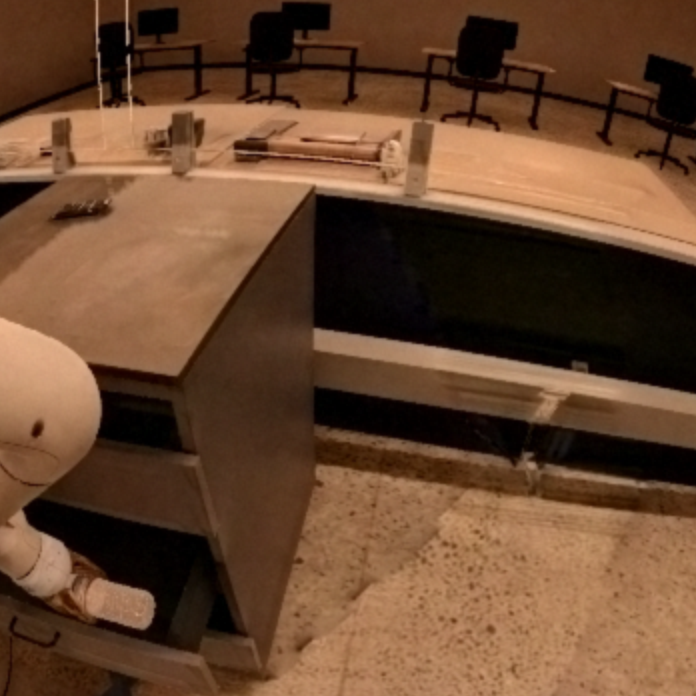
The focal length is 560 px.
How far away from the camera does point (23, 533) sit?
0.652 m

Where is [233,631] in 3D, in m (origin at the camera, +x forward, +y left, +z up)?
(0.976, 0.236, -0.540)

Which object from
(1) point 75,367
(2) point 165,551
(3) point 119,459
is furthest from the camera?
(2) point 165,551

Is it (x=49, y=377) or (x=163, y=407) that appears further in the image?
(x=163, y=407)

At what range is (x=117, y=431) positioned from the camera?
0.830 m

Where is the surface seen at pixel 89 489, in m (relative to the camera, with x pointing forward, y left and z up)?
(0.711, 0.367, -0.186)

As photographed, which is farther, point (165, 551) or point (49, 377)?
point (165, 551)

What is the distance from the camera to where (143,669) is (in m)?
0.712

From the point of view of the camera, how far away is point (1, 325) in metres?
0.371

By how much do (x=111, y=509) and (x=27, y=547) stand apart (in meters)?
0.137

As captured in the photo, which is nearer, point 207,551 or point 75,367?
point 75,367

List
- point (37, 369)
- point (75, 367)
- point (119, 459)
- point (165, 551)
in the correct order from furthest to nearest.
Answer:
point (165, 551) > point (119, 459) > point (75, 367) > point (37, 369)

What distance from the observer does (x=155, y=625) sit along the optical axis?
80.6 centimetres

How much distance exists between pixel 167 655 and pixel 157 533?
1.050 ft

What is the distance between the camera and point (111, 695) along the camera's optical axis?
1013mm

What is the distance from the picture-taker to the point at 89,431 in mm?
429

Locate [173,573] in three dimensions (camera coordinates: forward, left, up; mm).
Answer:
(892, 315, -382)

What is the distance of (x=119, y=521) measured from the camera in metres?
0.977

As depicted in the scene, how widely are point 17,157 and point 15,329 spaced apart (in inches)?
68.76

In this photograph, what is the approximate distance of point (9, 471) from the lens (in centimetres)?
43.9

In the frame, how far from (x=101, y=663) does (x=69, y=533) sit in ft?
0.932

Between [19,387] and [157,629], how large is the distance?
24.23 inches
